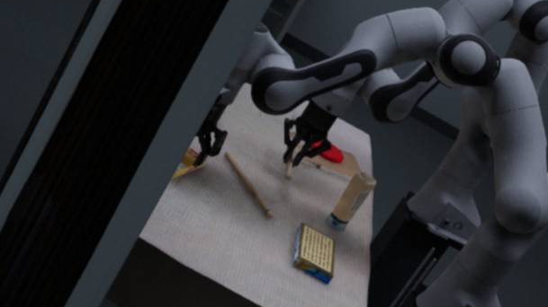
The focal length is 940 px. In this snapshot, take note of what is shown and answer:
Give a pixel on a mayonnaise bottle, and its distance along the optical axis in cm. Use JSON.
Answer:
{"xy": [356, 194], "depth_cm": 214.9}

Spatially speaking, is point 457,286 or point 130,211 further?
point 457,286

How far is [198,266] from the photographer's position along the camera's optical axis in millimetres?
1767

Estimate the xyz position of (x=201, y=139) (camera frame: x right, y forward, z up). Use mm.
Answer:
(-155, 2006, 30)

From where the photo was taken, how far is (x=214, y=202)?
2015mm

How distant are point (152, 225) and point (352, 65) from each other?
0.508 meters

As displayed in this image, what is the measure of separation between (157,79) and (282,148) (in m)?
1.066

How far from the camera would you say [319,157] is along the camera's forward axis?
8.190 feet

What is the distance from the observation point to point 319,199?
230.4 centimetres

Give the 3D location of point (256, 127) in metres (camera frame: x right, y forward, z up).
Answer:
(-0.045, 2.482, 0.068)

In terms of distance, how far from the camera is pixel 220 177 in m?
2.131

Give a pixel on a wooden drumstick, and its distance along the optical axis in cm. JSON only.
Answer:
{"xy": [264, 207], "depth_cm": 208.9}

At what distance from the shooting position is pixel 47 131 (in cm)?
184.2

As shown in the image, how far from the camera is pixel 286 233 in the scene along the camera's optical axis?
2063 mm

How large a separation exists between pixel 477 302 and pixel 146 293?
0.711m

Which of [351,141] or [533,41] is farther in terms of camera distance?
[351,141]

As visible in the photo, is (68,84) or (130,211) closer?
(130,211)

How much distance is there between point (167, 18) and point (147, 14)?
0.502 ft

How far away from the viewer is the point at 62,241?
1575 mm
